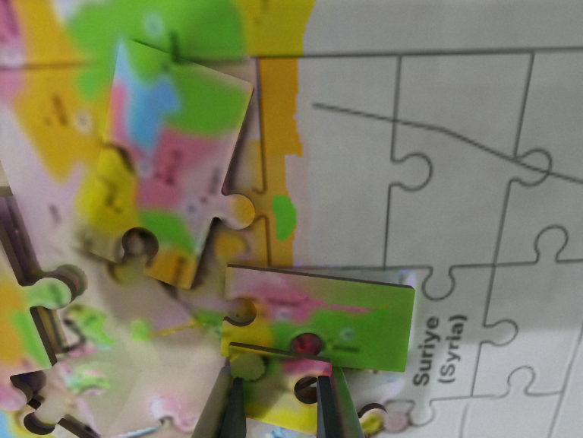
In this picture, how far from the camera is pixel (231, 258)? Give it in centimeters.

6.5 cm.

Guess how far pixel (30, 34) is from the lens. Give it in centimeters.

5.1 cm.

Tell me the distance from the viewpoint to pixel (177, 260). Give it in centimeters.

6.2 cm.

